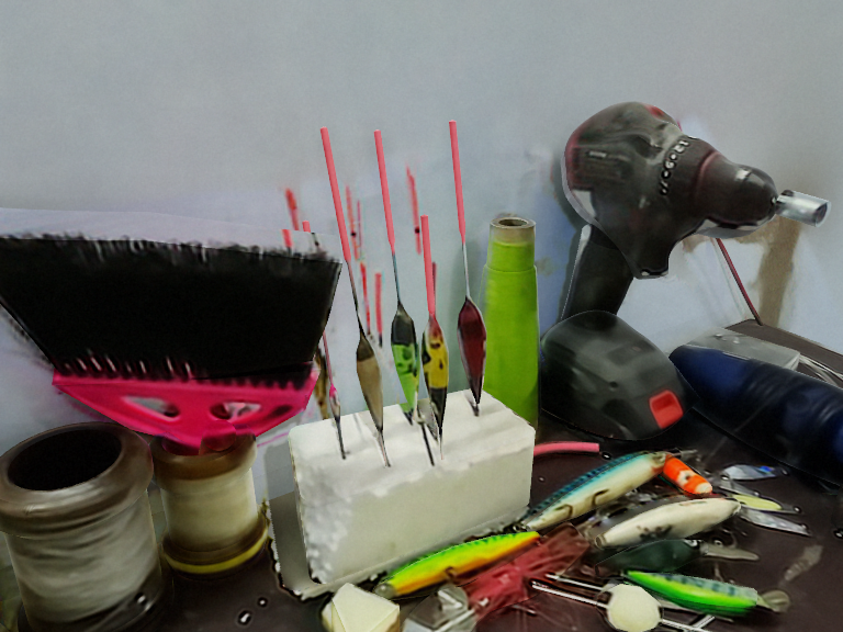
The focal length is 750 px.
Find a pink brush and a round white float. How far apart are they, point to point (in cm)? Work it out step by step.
Pink brush: pixel (235, 346), depth: about 38.5 cm
Round white float: pixel (629, 604), depth: about 38.8 cm
Gap across the image: about 24.2 cm
Depth gap = 38.8 - 38.5 = 0.3 cm
Total distance = sqrt(gap across the image^2 + depth gap^2) = sqrt(24.2^2 + 0.3^2) = 24.2 cm
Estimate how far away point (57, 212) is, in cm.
33.6
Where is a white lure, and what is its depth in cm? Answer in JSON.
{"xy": [652, 520], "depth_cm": 44.7}
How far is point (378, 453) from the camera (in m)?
0.444
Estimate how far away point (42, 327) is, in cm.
36.2
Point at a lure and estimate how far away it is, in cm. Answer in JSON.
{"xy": [517, 583], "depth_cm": 42.0}
